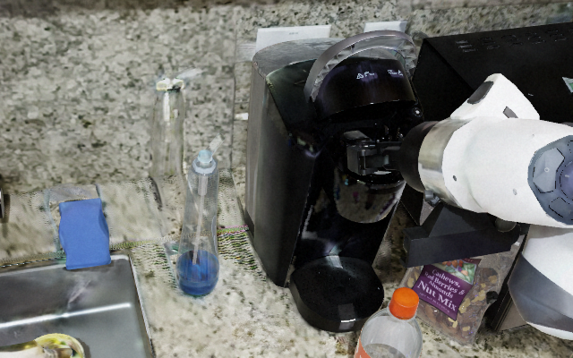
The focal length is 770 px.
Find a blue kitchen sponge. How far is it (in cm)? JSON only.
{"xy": [90, 246], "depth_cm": 110.2}
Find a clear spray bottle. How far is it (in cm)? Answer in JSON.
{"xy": [197, 240], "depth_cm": 100.8}
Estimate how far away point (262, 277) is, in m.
1.115
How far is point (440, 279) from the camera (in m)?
1.038
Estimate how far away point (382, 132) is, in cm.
96.0
